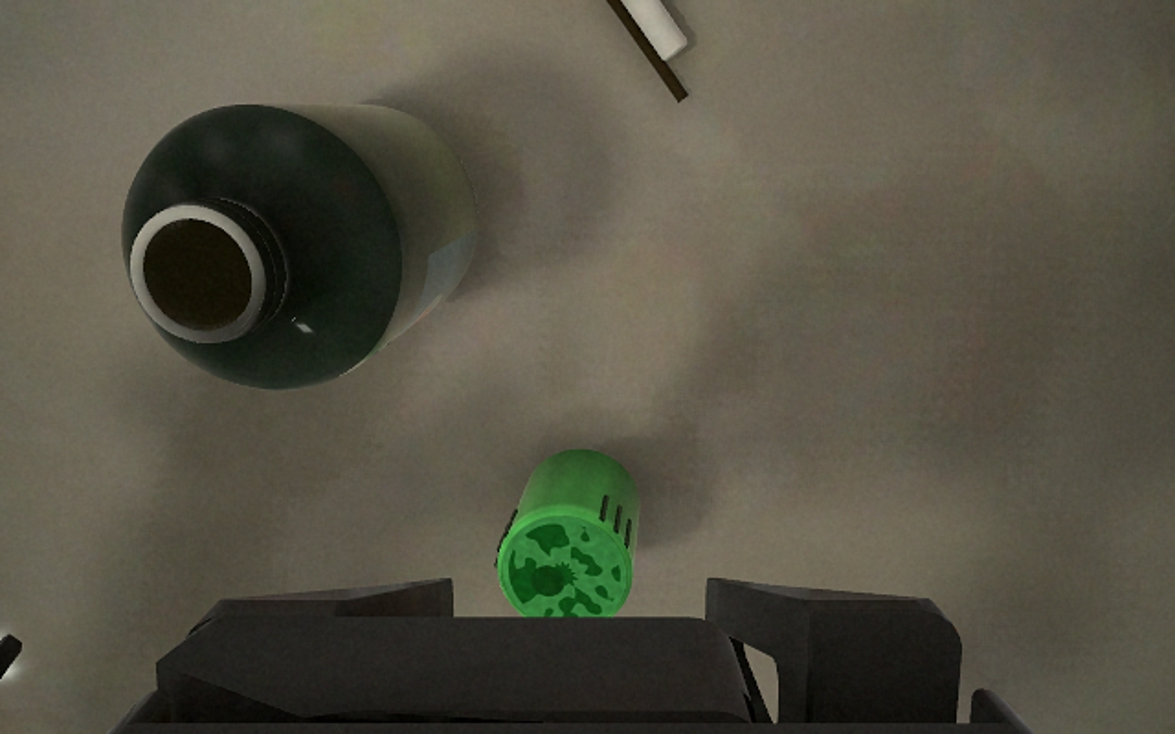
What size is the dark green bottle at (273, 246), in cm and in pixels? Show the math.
Actual span ≈ 8.6 cm
Edge pixels: (121, 246), (475, 246)
Span in pixels = 475 − 121 = 354 px
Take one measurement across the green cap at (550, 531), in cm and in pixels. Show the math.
Actual span ≈ 3.7 cm
Edge pixels: (504, 527), (636, 541)
Span in pixels = √((636 − 504)² + (541 − 527)²) = 133 px
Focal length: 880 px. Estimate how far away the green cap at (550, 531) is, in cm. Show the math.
Depth = focal length × actual span / span in pixels = 880 × 3.7 / 133 = 24.5 cm
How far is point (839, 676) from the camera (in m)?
0.12
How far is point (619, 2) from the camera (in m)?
0.23
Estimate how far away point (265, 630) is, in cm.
11.1
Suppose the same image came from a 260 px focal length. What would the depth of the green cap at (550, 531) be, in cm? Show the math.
Depth = focal length × actual span / span in pixels = 260 × 3.7 / 133 = 7.2 cm
